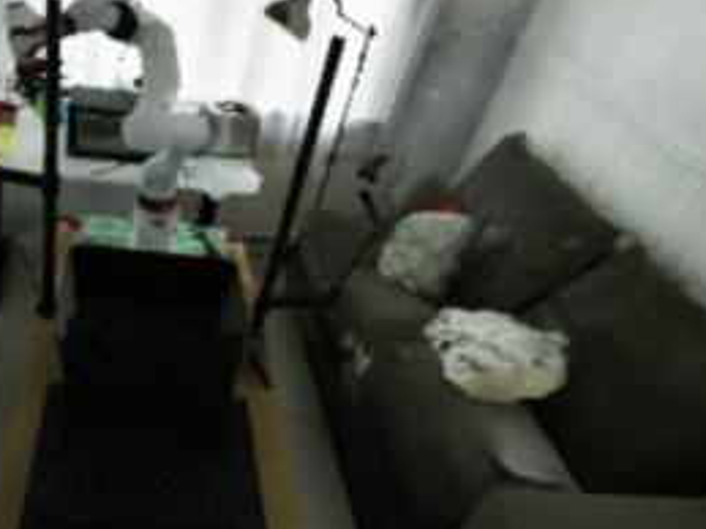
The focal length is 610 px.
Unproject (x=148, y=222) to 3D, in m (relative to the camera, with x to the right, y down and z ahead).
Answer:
(-0.588, -0.128, 1.714)

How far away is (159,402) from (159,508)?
0.214m

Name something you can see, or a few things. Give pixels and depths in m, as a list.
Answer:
- lamp (295, 4): 2.107 m

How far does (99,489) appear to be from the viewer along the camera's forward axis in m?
0.995

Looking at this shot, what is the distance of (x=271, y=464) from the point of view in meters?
1.311

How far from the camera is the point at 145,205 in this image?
5.636ft

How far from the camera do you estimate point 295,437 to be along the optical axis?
2.336 meters

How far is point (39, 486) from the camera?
972 mm

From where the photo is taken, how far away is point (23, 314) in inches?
92.55

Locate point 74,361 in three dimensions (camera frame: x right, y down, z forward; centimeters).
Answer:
(-51.7, 18.4, 106.4)

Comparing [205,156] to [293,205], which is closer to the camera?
[293,205]

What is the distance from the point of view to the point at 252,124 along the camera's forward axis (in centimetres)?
237.0

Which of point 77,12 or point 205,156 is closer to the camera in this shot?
point 77,12

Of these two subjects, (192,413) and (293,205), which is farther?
(293,205)

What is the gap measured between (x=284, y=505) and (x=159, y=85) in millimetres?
1119

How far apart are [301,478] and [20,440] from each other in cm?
124.1

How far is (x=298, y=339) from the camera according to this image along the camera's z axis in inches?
110.65

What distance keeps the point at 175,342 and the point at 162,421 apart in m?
0.184
